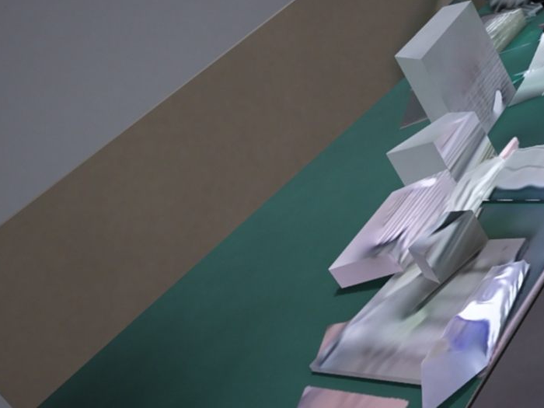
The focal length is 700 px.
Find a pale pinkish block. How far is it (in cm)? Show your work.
Location: (404, 224)
Endpoints: (353, 285), (448, 170)
Apparent size = √((448 - 353)² + (285 - 170)²) = 149 px
Real size ≈ 31.6 cm
Distance = focal length · real size / apparent size = 700 · 31.6 / 149 = 148.5 cm
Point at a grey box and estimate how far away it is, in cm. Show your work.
Location: (465, 230)
Endpoints: (419, 268), (476, 217)
Apparent size = √((476 - 419)² + (268 - 217)²) = 76 px
Real size ≈ 13.6 cm
Distance = focal length · real size / apparent size = 700 · 13.6 / 76 = 125.3 cm
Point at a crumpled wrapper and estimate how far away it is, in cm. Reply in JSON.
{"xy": [486, 319], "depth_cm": 105.4}
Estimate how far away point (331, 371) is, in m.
1.210
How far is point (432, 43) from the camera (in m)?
1.548
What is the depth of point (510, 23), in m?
2.055
